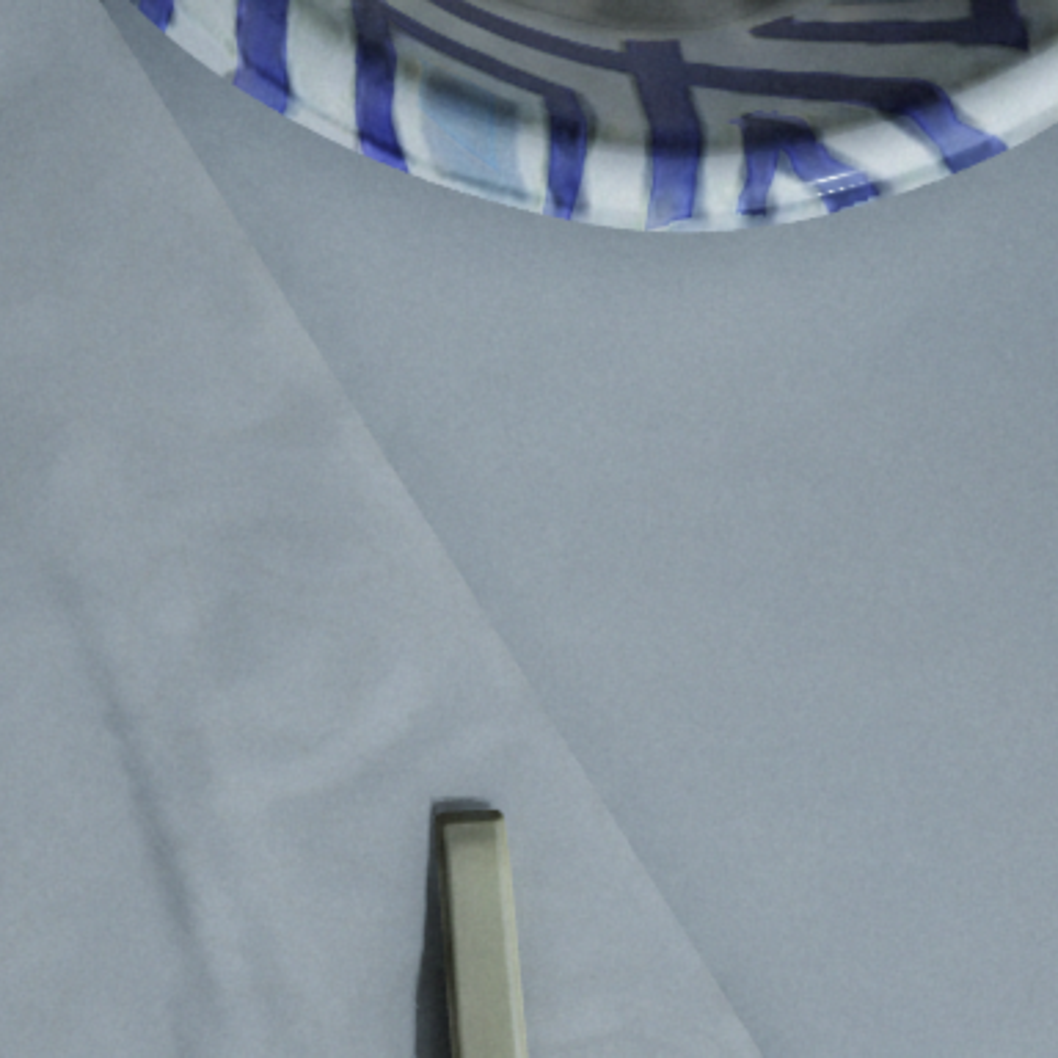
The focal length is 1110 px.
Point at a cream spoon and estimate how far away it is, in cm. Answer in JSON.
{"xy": [480, 927], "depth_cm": 17.5}
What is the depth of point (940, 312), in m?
0.152
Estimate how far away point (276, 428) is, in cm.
15.7
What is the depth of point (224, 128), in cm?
14.8
